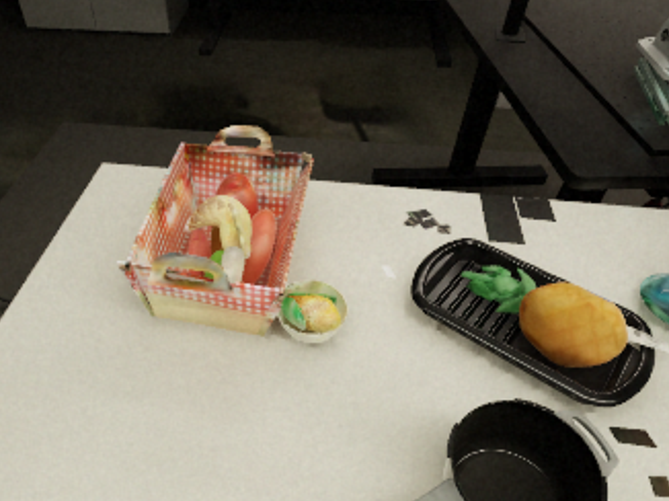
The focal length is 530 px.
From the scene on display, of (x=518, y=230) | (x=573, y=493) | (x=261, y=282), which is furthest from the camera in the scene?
(x=518, y=230)

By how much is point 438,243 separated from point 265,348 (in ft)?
0.97

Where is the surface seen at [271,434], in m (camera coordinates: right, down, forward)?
(-0.067, 0.187, 0.533)

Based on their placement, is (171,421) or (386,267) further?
(386,267)

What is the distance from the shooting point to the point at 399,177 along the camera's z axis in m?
2.08

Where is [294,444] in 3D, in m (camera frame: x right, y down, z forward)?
(-0.044, 0.194, 0.528)

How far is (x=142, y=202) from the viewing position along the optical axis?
2.545 ft

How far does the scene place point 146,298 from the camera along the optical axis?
0.59m

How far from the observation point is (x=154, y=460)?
1.634 feet

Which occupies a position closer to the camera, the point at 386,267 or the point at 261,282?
the point at 261,282

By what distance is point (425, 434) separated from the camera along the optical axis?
1.816 feet

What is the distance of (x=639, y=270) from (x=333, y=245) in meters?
0.40

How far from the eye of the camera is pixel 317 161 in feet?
7.29

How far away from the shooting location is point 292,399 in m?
0.56

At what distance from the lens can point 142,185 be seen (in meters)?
0.80

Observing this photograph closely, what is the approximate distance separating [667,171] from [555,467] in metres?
0.58

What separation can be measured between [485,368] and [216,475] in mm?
314
